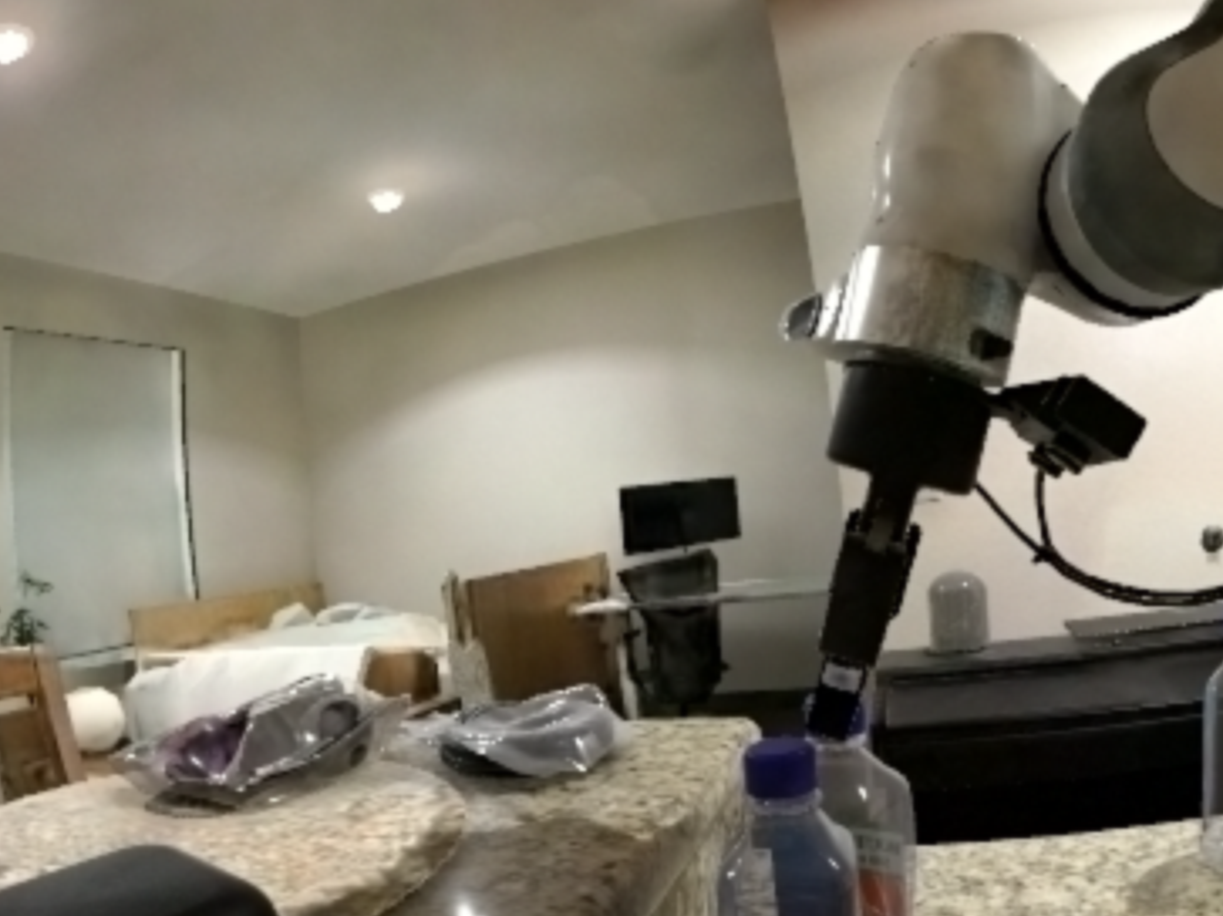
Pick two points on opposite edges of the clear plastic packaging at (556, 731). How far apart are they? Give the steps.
Actual size ~ 13.1 cm
Edge pixels: (438, 753), (622, 720)
Apparent size = sqrt((622 - 438)**2 + (753 - 720)**2) = 187 px
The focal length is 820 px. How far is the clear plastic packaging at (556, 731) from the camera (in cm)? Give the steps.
Depth = focal length * actual size / apparent size = 820 * 13.1 / 187 = 57.4 cm
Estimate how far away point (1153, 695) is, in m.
1.22
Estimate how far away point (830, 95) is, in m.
1.71
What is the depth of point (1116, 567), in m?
1.58
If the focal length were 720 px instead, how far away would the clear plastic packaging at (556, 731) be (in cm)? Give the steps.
Depth = focal length * actual size / apparent size = 720 * 13.1 / 187 = 50.4 cm
